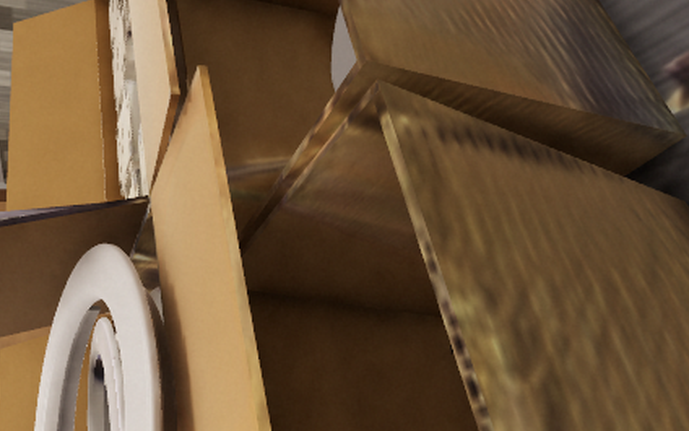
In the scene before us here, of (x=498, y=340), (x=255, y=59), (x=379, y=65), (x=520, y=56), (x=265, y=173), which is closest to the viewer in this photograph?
(x=498, y=340)

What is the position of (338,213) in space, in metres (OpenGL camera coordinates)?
(-0.002, 0.001, -0.151)

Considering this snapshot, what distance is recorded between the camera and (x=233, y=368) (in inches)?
4.89

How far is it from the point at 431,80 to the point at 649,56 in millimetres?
97

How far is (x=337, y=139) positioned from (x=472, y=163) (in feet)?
0.10

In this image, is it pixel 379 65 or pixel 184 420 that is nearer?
pixel 379 65

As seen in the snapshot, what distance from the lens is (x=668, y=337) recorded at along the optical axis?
120 millimetres

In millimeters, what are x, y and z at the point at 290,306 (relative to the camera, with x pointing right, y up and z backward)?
(-22, -36, -205)

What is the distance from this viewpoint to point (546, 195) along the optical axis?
122 millimetres

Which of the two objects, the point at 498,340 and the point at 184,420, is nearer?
the point at 498,340

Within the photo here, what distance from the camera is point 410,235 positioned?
167 mm

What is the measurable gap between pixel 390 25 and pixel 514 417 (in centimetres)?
8.3

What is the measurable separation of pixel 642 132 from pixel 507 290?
9.2 cm

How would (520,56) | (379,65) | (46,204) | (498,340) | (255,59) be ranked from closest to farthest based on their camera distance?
(498,340)
(379,65)
(520,56)
(255,59)
(46,204)

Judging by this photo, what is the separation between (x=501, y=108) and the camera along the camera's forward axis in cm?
13.4

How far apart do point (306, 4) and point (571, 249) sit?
0.22 metres

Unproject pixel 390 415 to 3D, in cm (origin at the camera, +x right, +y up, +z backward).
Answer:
(1.6, -7.6, -20.3)

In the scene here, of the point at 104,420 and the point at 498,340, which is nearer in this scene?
the point at 498,340

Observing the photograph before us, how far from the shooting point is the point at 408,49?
11.8 centimetres

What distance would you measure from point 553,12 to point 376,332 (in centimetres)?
13.2

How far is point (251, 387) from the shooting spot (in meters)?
0.11

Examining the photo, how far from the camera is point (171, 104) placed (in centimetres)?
16.2

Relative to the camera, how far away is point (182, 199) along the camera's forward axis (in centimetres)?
16.6
